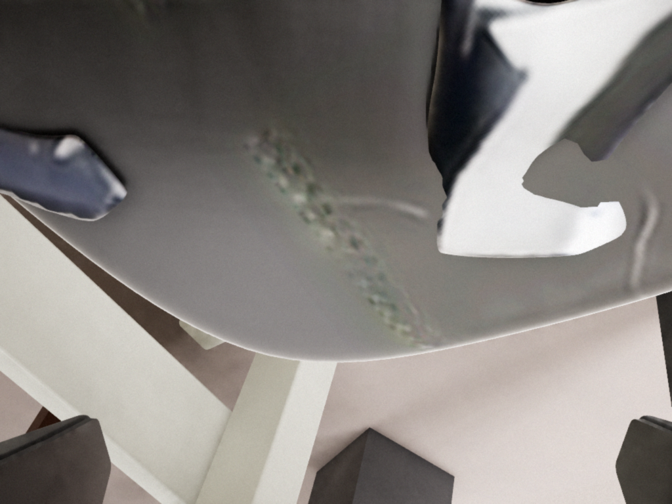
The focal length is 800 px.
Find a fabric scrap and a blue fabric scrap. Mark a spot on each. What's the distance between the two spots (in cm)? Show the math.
Fabric scrap: pixel (588, 94), depth ~ 18.8 cm
Blue fabric scrap: pixel (65, 173), depth ~ 23.5 cm
Gap across the image ~ 13.9 cm
Depth gap = 23.5 - 18.8 = 4.7 cm
Straight-line distance = sqrt(gap across the image**2 + depth gap**2) = sqrt(13.9**2 + 4.7**2) = 14.7 cm
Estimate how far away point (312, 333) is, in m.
0.263
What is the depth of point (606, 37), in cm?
17.8
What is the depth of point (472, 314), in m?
0.245
